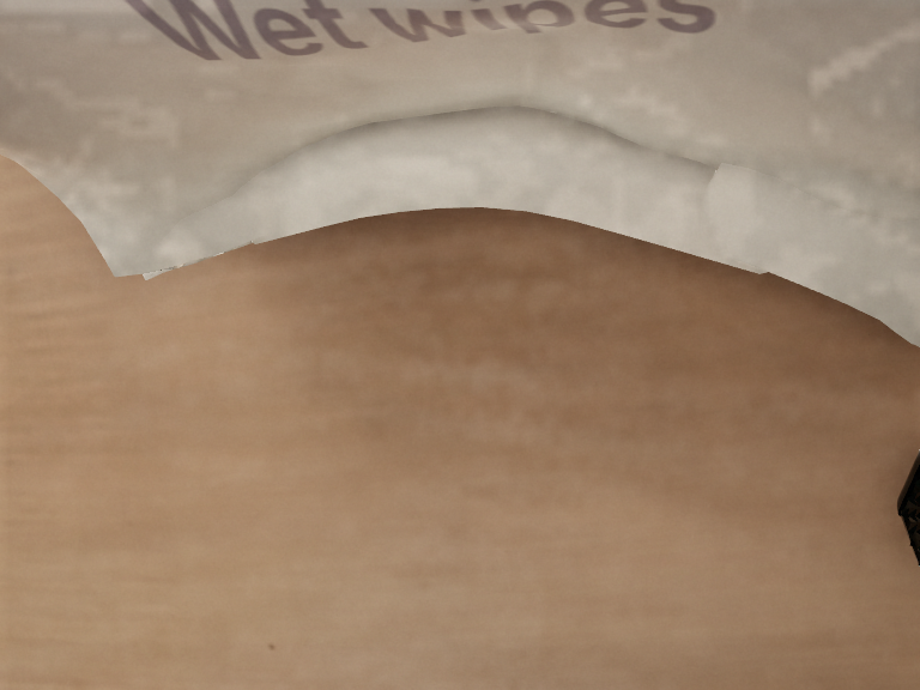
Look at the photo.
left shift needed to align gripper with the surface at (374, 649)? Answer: Yes
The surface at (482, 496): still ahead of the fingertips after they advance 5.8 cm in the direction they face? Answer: No
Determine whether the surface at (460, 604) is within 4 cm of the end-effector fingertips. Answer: No
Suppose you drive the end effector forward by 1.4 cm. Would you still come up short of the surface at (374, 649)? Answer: Yes
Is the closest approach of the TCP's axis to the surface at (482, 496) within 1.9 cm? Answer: No
